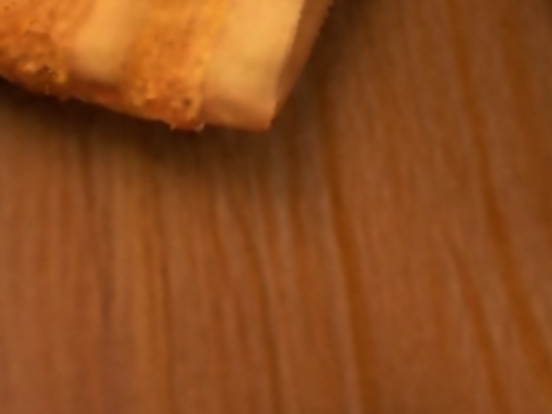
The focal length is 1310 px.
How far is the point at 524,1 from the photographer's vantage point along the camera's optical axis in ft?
0.965

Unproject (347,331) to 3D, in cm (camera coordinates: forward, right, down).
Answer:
(25.7, 1.4, 2.4)

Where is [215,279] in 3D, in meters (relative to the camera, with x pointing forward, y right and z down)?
(0.256, -0.012, 0.014)

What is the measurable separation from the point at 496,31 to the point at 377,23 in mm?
26

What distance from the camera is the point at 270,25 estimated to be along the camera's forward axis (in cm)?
23.8

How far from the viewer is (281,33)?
0.779ft

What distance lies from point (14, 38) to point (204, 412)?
7.9 centimetres

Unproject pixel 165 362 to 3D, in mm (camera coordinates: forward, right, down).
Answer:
(247, -21, 30)

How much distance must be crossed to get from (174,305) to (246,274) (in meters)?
0.016

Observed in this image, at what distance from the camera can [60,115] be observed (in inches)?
10.37

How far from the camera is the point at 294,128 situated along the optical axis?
27.2cm

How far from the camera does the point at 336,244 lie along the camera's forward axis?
263 mm

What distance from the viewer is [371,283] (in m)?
0.262

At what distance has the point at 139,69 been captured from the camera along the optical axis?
236 mm

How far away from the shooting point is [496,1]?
29.3cm

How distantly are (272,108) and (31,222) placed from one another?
0.054m
